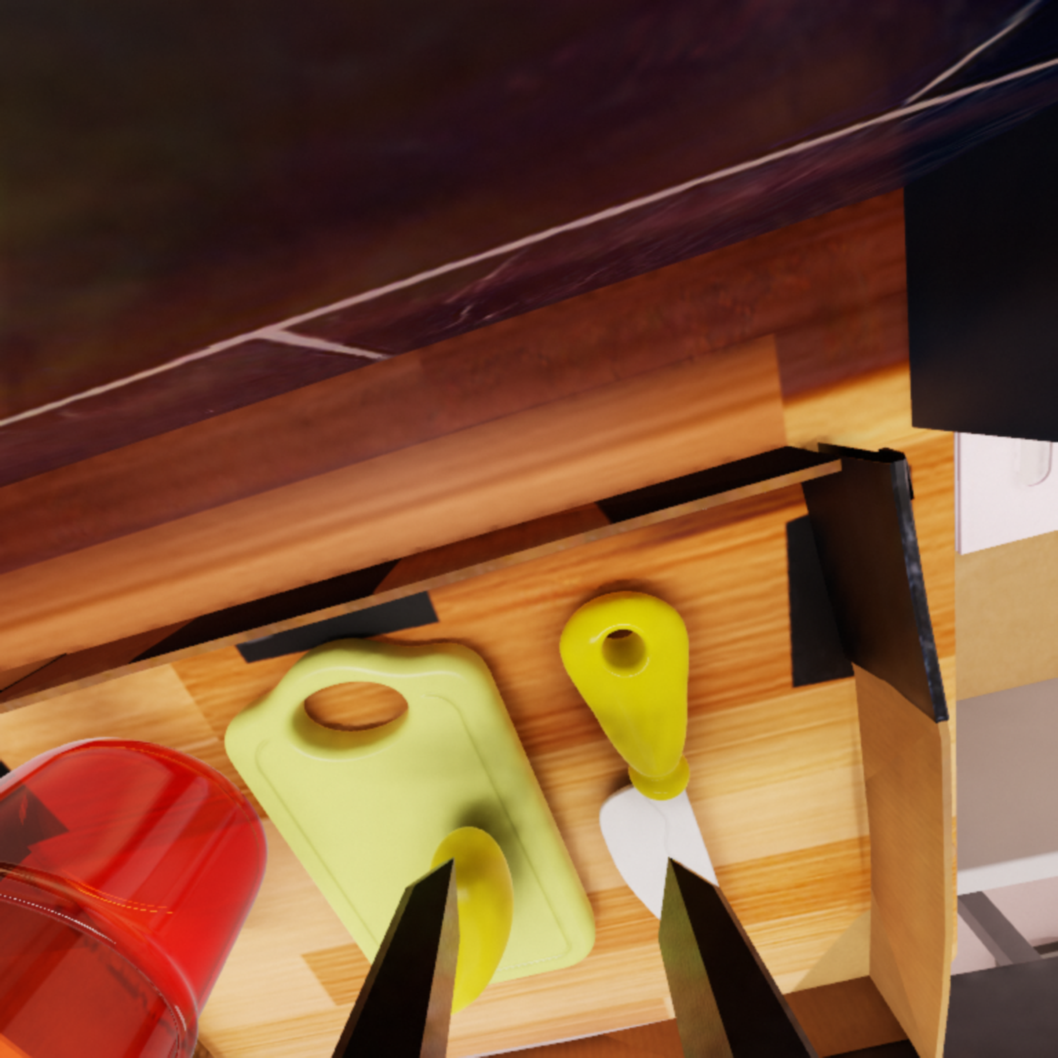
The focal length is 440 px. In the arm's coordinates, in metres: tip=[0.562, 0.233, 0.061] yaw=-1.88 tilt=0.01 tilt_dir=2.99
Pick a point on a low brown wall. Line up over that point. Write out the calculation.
Low brown wall: at (405, 573)
Going straight down, the gripper lands at: (550, 747)
Error right in the image: about -0.034 m
Error up in the image: about 0.064 m
Image right, in the arm's axes = (cos(yaw), sin(yaw)) = (cos(-1.88), sin(-1.88)) = (-0.304, -0.953)
Image up, in the arm's axes = (-sin(yaw), cos(yaw)) = (0.953, -0.304)
Move = error right * image right + error up * image up = -0.034 * (-0.304, -0.953) + 0.064 * (0.953, -0.304) = (0.071, 0.013) m
Goal = tip + move = (0.562, 0.233) + (0.071, 0.013) = (0.633, 0.246) m
Distance to move = sqrt(0.071^2 + 0.013^2) = 0.072 m
Lined up before the move (within 0.02 m)? 0.072 >= 0.02, so no
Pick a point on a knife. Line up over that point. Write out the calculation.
Knife: at (644, 679)
Going straight down, the gripper lands at: (550, 747)
Error right in the image: about 0.022 m
Error up in the image: about 0.036 m
Image right, in the arm's axes = (cos(yaw), sin(yaw)) = (cos(-1.88), sin(-1.88)) = (-0.304, -0.953)
Image up, in the arm's axes = (-sin(yaw), cos(yaw)) = (0.953, -0.304)
Move = error right * image right + error up * image up = 0.022 * (-0.304, -0.953) + 0.036 * (0.953, -0.304) = (0.028, -0.032) m
Goal = tip + move = (0.562, 0.233) + (0.028, -0.032) = (0.590, 0.201) m
Distance to move = sqrt(0.028^2 + (-0.032)^2) = 0.043 m
Lined up before the move (within 0.02 m)? 0.043 >= 0.02, so no
